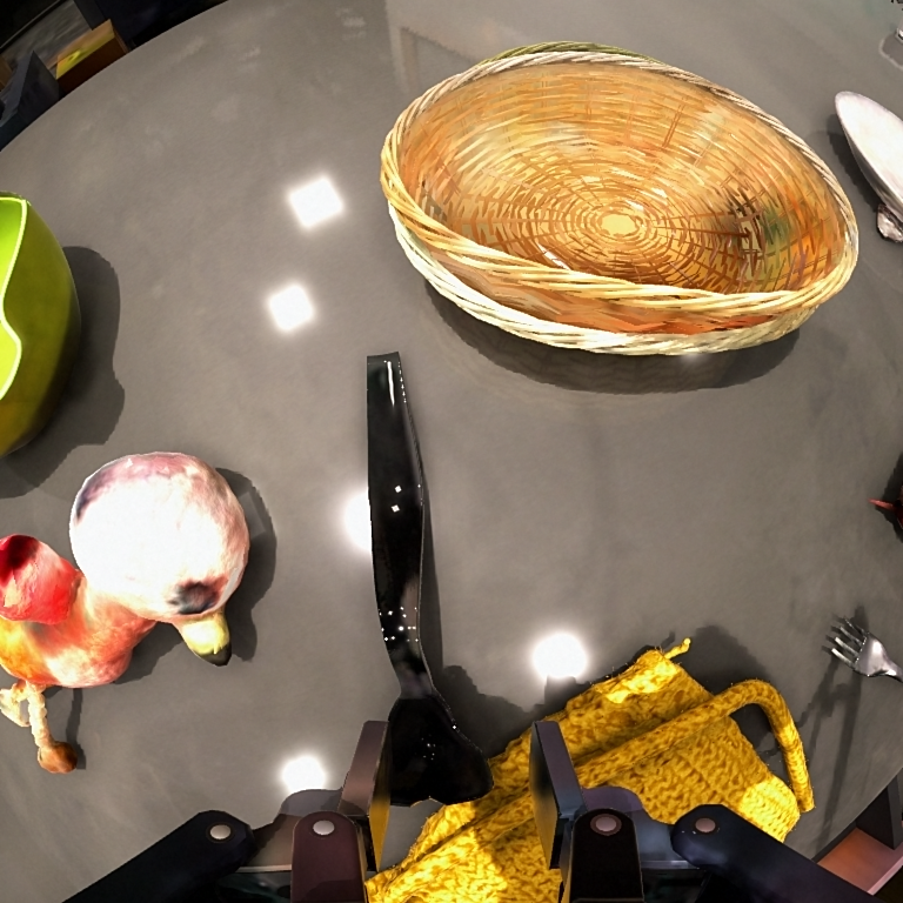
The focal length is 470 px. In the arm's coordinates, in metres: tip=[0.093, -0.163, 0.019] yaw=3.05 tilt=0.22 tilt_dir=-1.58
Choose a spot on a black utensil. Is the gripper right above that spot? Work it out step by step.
Black utensil: pixel (433, 738)
Where the gripper would land: (460, 668)
Offset right in the image ≈ -0.013 m
Offset up in the image ≈ -0.034 m
Image right, in the arm's axes = (cos(yaw), sin(yaw)) = (cos(3.05), sin(3.05)) = (-0.996, 0.091)
Image up, in the arm's axes = (-sin(yaw), cos(yaw)) = (-0.091, -0.996)
Move = offset right × image right + offset up × image up = -0.013 × (-0.996, 0.091) + (-0.034) × (-0.091, -0.996) = (0.016, 0.033) m
Goal = tip + move = (0.093, -0.163) + (0.016, 0.033) = (0.109, -0.130) m
Length of the move = √(0.016² + 0.033²) = 0.037 m
Lined up (within 0.02 m)? 0.037 ≥ 0.02, so no
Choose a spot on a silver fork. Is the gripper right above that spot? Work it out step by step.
Silver fork: pixel (870, 663)
Where the gripper would land: (460, 668)
Offset right in the image ≈ 0.247 m
Offset up in the image ≈ -0.034 m
Image right, in the arm's axes = (cos(yaw), sin(yaw)) = (cos(3.05), sin(3.05)) = (-0.996, 0.091)
Image up, in the arm's axes = (-sin(yaw), cos(yaw)) = (-0.091, -0.996)
Move = offset right × image right + offset up × image up = 0.247 × (-0.996, 0.091) + (-0.034) × (-0.091, -0.996) = (-0.243, 0.056) m
Goal = tip + move = (0.093, -0.163) + (-0.243, 0.056) = (-0.150, -0.107) m
Length of the move = √((-0.243)² + 0.056²) = 0.249 m
Lined up (within 0.02 m)? 0.249 ≥ 0.02, so no
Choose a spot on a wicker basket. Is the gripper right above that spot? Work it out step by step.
Wicker basket: pixel (554, 219)
Where the gripper would land: (460, 668)
Offset right in the image ≈ 0.051 m
Offset up in the image ≈ 0.220 m
Image right, in the arm's axes = (cos(yaw), sin(yaw)) = (cos(3.05), sin(3.05)) = (-0.996, 0.091)
Image up, in the arm's axes = (-sin(yaw), cos(yaw)) = (-0.091, -0.996)
Move = offset right × image right + offset up × image up = 0.051 × (-0.996, 0.091) + 0.220 × (-0.091, -0.996) = (-0.071, -0.214) m
Goal = tip + move = (0.093, -0.163) + (-0.071, -0.214) = (0.022, -0.377) m
Length of the move = √((-0.071)² + (-0.214)²) = 0.225 m
Lined up (within 0.02 m)? 0.225 ≥ 0.02, so no
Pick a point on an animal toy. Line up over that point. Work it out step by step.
Animal toy: pixel (158, 521)
Where the gripper would land: (460, 668)
Offset right in the image ≈ -0.109 m
Offset up in the image ≈ 0.061 m
Image right, in the arm's axes = (cos(yaw), sin(yaw)) = (cos(3.05), sin(3.05)) = (-0.996, 0.091)
Image up, in the arm's axes = (-sin(yaw), cos(yaw)) = (-0.091, -0.996)
Move = offset right × image right + offset up × image up = -0.109 × (-0.996, 0.091) + 0.061 × (-0.091, -0.996) = (0.103, -0.071) m
Goal = tip + move = (0.093, -0.163) + (0.103, -0.071) = (0.196, -0.234) m
Length of the move = √(0.103² + (-0.071)²) = 0.125 m
Already lined up (within 0.02 m)? 0.125 ≥ 0.02, so no
